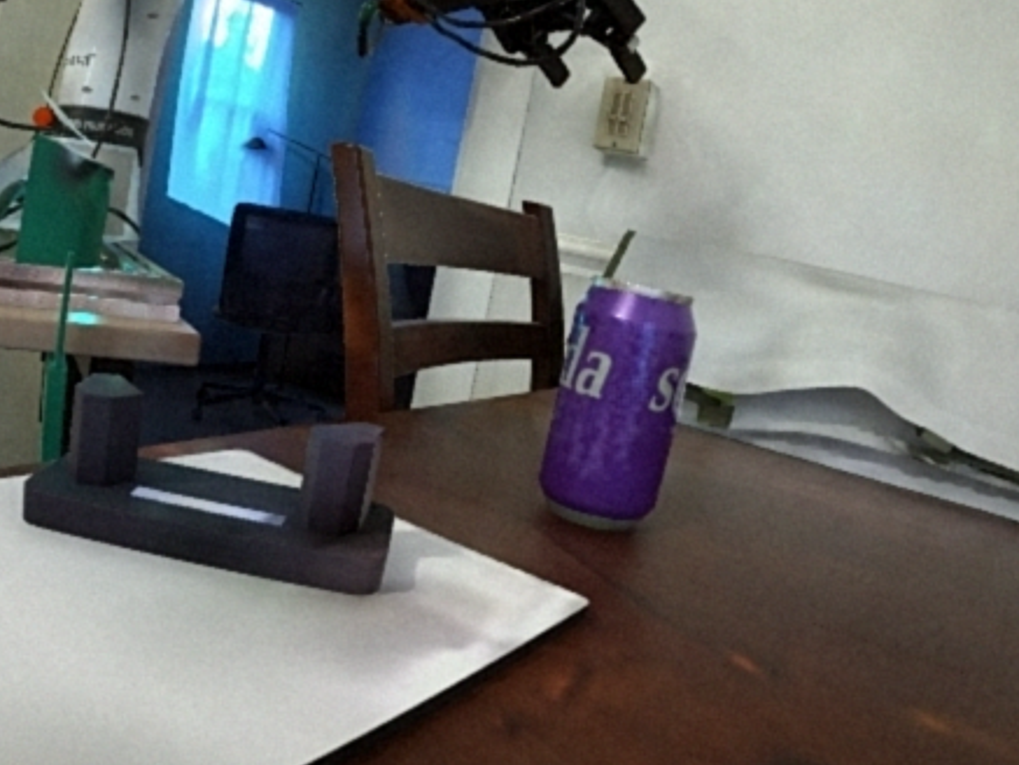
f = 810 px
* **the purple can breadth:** 0.063 m
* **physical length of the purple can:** 0.124 m
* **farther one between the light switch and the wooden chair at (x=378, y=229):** the light switch
